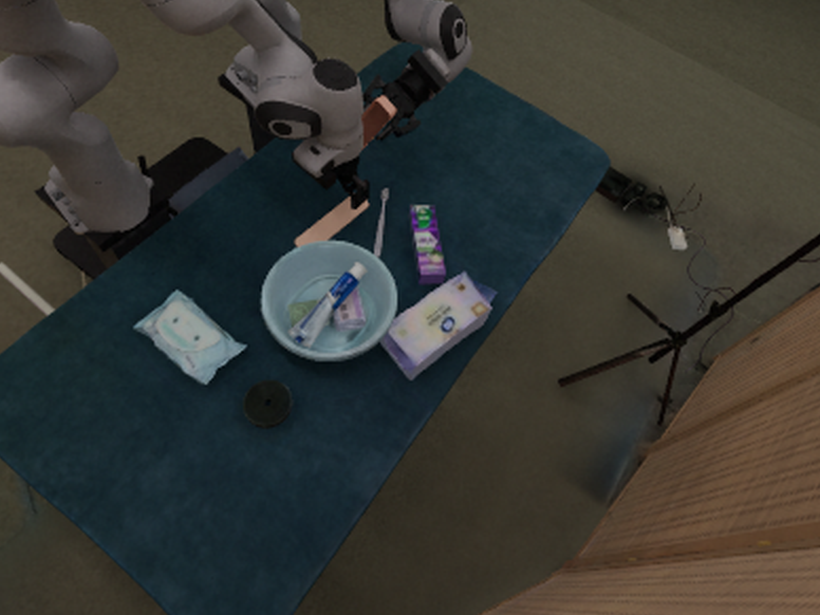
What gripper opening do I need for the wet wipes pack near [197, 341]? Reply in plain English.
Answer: The true width of the wet wipes pack near [197, 341] is 3.8 inches.
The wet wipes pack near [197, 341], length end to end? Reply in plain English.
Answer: Measured along its longest side, the wet wipes pack near [197, 341] is about 6.9 inches.
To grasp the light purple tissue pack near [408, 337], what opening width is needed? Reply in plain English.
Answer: In reality, the light purple tissue pack near [408, 337] is 4.3 inches wide.
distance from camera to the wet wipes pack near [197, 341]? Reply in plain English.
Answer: The camera is separated from the wet wipes pack near [197, 341] by 40.3 inches.
